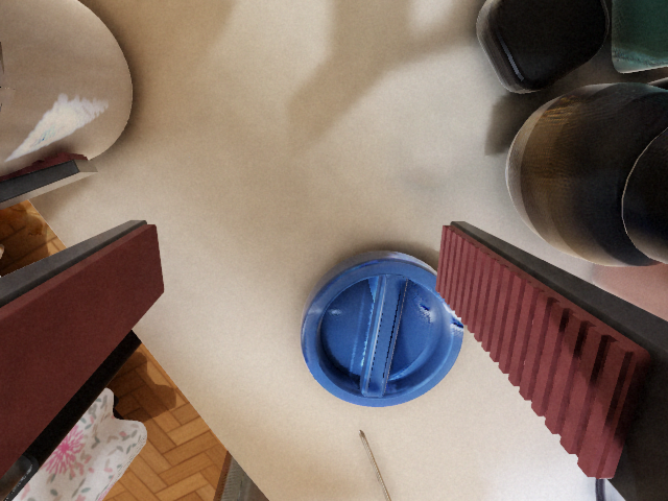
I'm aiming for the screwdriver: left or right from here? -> Right!
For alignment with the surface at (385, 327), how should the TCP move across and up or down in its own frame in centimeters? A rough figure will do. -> Shift 4 cm right and 6 cm down.
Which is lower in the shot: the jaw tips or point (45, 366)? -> In the shot, point (45, 366) appears lower than the jaw tips.
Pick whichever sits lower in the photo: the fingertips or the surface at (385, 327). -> In the photo, the surface at (385, 327) appears lower than the fingertips.
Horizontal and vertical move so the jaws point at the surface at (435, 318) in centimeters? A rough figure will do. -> Slide 7 cm right and 6 cm down.
